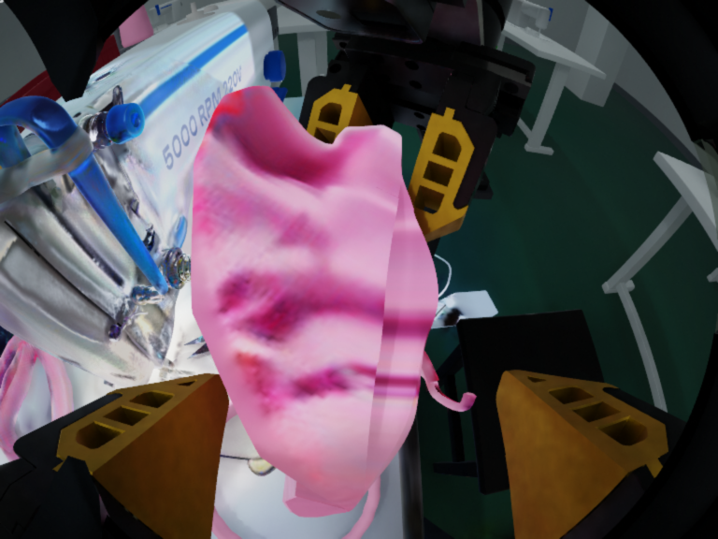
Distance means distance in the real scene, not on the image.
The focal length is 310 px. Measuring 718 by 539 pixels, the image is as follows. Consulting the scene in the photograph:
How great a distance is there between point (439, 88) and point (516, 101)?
39 mm

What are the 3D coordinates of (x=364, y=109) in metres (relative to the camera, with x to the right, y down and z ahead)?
(0.002, -0.073, 0.130)

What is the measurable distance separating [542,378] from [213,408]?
10.2 centimetres

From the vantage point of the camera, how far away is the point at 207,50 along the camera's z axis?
0.183 m

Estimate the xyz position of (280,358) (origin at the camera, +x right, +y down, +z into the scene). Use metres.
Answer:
(-0.017, 0.020, 0.065)

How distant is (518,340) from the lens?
60.1 cm

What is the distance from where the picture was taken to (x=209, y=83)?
0.644ft

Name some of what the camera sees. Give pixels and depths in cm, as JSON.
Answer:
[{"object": "blue dial", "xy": [270, 60], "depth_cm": 31.1}]

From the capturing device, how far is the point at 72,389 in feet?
0.735

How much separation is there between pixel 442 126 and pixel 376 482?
9.16 inches

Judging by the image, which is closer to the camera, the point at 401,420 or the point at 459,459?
the point at 401,420

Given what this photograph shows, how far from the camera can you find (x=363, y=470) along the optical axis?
0.208 ft

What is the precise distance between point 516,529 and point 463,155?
13.1 cm

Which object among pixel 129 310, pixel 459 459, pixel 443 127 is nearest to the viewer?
pixel 443 127

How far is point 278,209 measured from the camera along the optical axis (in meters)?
0.068

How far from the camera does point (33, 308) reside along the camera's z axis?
73 millimetres

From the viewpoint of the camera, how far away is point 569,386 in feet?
0.226

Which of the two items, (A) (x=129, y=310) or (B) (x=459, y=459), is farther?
(B) (x=459, y=459)
